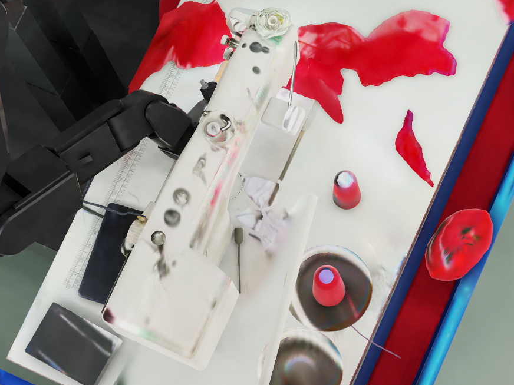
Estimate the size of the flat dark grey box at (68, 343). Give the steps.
Actual size ≈ 13.4 cm
Edge pixels: (38, 326), (108, 365)
Apparent size = √((108 − 38)² + (365 − 326)²) = 80 px
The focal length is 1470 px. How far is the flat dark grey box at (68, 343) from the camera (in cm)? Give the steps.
Depth = focal length × actual size / apparent size = 1470 × 13.4 / 80 = 246.2 cm
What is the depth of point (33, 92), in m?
2.826
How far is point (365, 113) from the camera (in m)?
2.480
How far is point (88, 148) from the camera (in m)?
2.311
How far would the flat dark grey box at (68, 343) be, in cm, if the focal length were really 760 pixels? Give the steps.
Depth = focal length × actual size / apparent size = 760 × 13.4 / 80 = 127.3 cm
